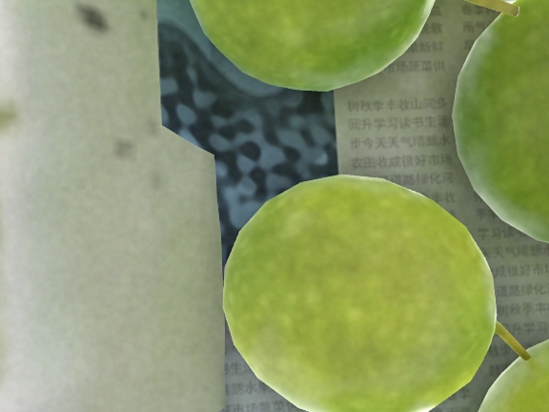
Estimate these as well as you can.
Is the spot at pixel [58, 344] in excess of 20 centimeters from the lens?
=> No.
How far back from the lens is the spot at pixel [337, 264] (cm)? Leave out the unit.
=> 10.7
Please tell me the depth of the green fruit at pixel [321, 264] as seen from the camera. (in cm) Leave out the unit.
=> 10.8
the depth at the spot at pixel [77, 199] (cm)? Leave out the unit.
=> 11.8
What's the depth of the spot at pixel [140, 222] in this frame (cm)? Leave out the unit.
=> 13.1
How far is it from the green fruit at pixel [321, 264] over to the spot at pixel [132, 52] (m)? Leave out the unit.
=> 0.067
